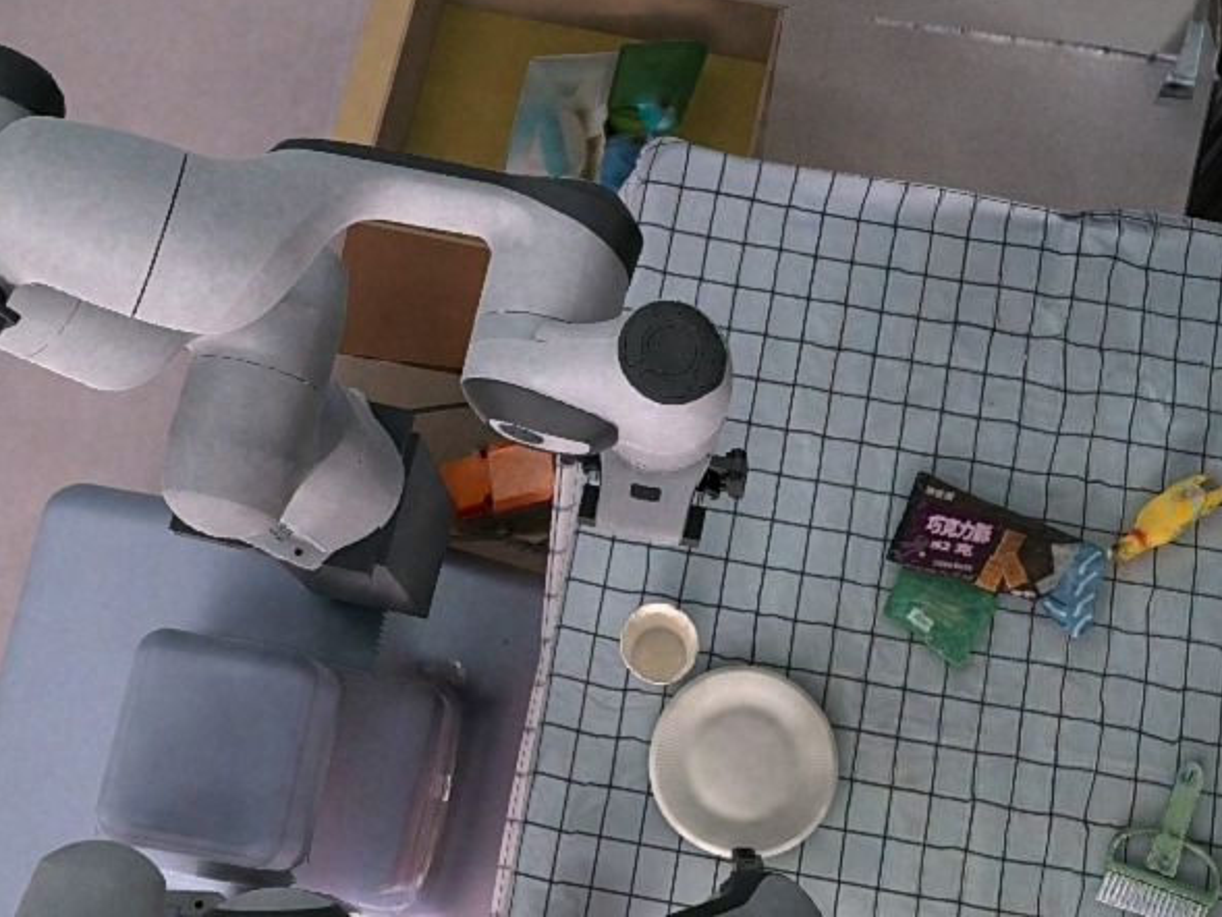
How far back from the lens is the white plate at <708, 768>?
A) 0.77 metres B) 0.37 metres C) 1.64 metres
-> C)
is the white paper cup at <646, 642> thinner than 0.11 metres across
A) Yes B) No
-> A)
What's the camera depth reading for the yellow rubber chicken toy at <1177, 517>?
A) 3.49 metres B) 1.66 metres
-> B)
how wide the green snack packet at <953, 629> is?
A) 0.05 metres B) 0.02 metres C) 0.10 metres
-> C)
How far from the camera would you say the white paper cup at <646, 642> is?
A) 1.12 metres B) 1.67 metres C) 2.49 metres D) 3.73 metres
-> B)
